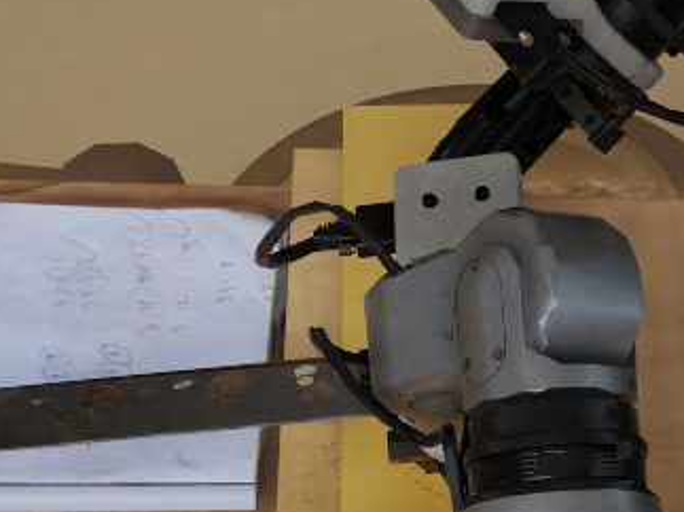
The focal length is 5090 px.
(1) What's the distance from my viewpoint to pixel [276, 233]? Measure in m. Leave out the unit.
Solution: 1.83
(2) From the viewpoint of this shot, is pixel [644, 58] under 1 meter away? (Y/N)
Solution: N
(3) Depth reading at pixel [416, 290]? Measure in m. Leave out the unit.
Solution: 1.77
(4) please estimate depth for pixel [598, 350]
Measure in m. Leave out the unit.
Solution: 1.74
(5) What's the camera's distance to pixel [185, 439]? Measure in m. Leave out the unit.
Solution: 2.09
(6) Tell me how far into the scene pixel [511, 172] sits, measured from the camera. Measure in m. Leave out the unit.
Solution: 1.90
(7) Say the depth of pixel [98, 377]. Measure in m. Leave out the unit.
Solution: 2.12
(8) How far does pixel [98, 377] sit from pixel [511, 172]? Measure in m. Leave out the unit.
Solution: 0.29
